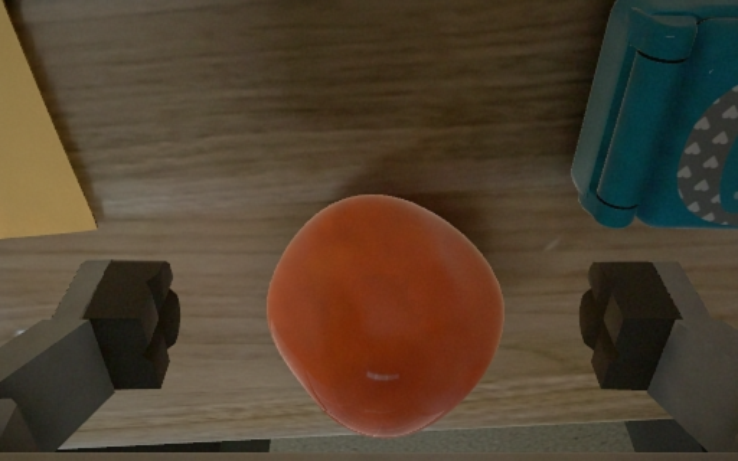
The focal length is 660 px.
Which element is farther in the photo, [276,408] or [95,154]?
[276,408]

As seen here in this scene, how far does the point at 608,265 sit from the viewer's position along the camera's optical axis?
0.117 m

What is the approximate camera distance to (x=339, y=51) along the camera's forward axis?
0.511 feet

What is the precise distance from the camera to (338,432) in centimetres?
24.7

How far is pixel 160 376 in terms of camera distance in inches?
4.60

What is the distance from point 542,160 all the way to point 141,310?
4.35 inches

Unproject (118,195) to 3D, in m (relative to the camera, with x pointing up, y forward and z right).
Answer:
(0.010, 0.181, -0.069)

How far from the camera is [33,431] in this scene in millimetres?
103

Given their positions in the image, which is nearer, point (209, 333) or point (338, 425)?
point (209, 333)

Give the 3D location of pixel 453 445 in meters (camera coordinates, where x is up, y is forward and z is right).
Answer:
(-0.562, 1.718, 0.220)

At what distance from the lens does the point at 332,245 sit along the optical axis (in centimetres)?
15.0

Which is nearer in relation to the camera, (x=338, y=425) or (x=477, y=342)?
(x=477, y=342)

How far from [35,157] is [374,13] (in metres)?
0.095

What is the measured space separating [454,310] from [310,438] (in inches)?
64.98

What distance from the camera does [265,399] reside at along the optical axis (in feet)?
0.772

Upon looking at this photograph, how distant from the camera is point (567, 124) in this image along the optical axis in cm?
16.7

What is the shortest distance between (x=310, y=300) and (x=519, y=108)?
2.77 inches

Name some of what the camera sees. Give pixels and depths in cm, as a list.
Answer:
- red rounded fruit [378,280]: 14.2 cm
